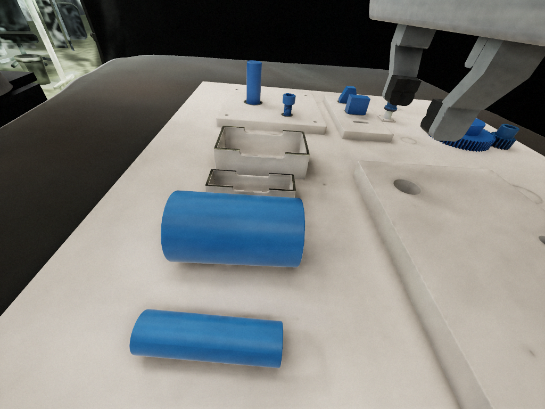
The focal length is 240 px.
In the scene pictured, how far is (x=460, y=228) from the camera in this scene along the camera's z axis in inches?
4.99

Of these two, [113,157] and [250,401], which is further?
[113,157]

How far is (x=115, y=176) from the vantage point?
17.2cm

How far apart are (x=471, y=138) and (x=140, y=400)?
317mm

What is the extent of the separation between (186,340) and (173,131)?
19.2 cm

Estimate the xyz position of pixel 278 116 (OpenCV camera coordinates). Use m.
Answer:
(0.006, -0.092, 0.244)

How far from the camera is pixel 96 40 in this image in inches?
47.50

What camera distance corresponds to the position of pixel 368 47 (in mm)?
796

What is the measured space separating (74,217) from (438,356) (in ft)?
0.636

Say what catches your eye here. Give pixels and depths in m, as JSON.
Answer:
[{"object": "thin blue cylinder", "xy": [231, 348], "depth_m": 0.076}, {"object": "large blue cylinder", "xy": [220, 232], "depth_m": 0.094}, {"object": "small blue gear", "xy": [506, 133], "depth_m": 0.239}]

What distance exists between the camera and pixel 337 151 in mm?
213

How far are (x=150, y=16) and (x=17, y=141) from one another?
1207 mm

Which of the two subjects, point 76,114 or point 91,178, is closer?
point 91,178

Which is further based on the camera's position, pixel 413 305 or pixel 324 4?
pixel 324 4

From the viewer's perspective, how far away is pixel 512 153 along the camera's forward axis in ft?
0.792

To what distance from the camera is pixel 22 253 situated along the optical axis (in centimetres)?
11.8

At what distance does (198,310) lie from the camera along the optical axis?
0.096 metres

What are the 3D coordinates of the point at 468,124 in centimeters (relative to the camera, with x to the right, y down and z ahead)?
(10.3, -4.2, 12.4)
